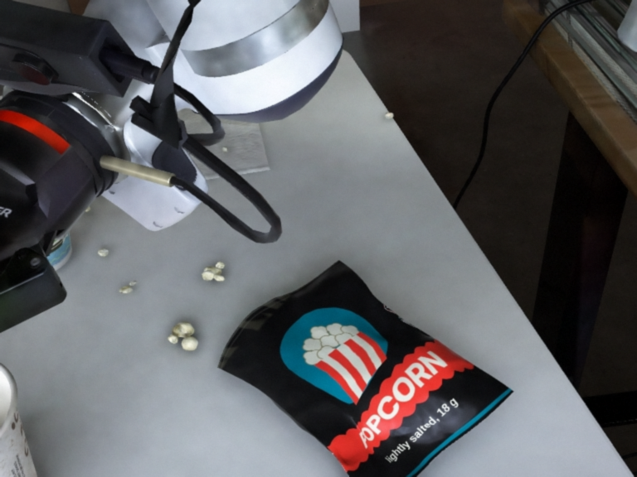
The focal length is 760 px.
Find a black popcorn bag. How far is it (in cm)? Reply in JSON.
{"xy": [363, 411], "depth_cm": 49.3}
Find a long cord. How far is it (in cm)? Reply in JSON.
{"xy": [550, 16], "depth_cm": 99.1}
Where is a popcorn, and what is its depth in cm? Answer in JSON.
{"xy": [180, 330], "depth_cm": 58.4}
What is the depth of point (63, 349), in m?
0.592
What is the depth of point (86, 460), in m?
0.511
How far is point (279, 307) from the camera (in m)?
0.556
